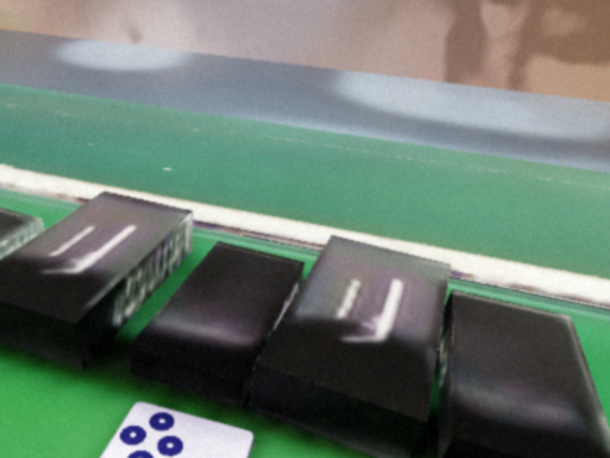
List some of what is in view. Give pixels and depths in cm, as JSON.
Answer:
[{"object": "black box", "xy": [508, 425], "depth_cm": 27.2}]

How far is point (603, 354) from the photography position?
394mm

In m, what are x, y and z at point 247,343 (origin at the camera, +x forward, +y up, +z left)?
(0.299, -0.079, 0.042)

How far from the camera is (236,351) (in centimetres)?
29.0

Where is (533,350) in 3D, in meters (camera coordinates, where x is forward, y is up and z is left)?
(0.339, -0.089, -0.142)

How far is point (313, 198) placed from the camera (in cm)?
57.3

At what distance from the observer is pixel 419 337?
0.31 metres

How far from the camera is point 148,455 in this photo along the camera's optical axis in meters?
0.22

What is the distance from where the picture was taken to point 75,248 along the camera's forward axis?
33.8cm

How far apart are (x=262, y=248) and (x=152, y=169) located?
0.702 feet

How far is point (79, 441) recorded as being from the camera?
23.2 centimetres

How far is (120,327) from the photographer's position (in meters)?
0.32
